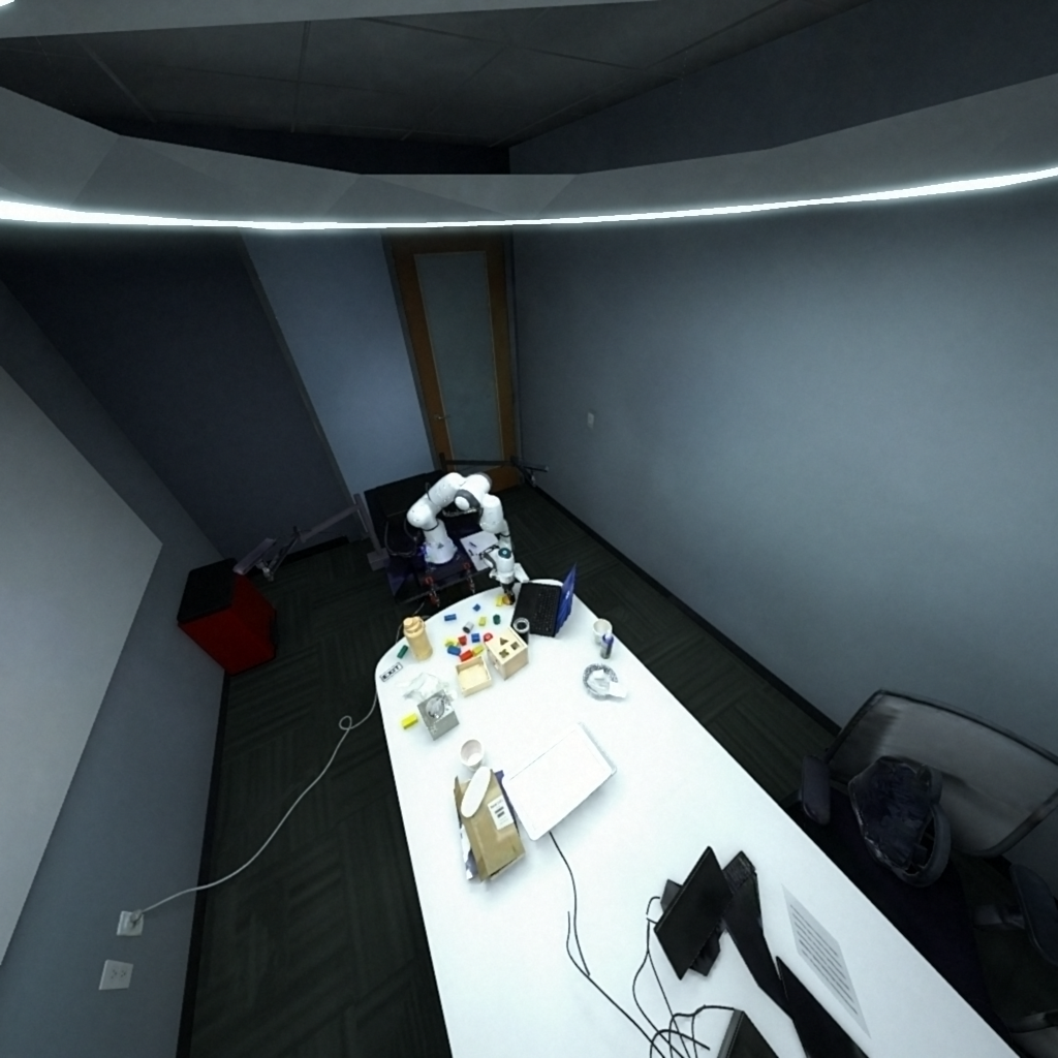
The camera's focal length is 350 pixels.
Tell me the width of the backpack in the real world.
1.0 feet wide.
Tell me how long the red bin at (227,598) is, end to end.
About 2.5 feet.
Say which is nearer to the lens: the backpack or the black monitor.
The black monitor is in front.
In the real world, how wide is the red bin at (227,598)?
About 1.8 feet.
